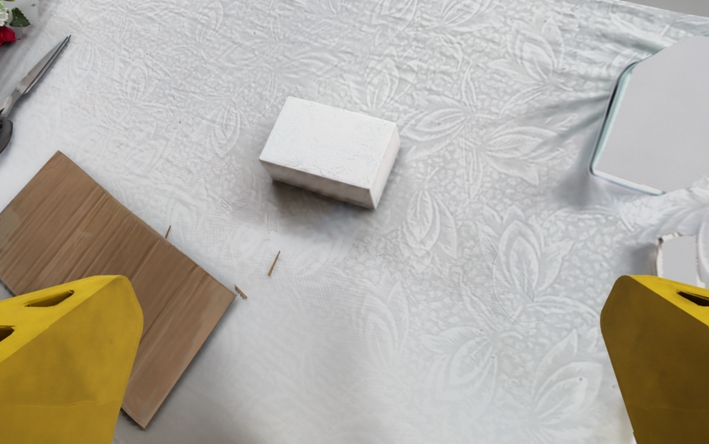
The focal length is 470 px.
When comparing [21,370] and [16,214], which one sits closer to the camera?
[21,370]

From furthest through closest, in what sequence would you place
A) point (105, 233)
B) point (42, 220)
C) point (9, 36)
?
point (9, 36), point (42, 220), point (105, 233)

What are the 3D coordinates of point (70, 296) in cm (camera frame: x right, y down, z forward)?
(-4.7, 1.2, 7.7)

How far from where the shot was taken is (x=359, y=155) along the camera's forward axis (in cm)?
35.9

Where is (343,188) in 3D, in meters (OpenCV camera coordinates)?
(-0.009, -0.026, 0.364)

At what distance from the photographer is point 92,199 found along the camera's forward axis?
43.1 centimetres

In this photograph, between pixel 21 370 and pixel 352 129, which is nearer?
pixel 21 370

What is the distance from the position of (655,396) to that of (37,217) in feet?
1.67

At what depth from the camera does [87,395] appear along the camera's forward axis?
77 mm

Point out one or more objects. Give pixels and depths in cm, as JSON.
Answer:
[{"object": "white block", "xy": [338, 137], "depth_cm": 36.8}, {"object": "scissors", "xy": [28, 84], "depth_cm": 49.8}]

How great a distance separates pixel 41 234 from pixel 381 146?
1.085ft

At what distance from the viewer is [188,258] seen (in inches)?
15.23

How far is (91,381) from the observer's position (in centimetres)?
7.8

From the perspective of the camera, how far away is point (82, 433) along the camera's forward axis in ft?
0.25

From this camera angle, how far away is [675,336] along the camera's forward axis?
2.90 inches

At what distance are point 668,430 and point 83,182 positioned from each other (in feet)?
1.59

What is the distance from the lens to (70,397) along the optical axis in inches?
2.85
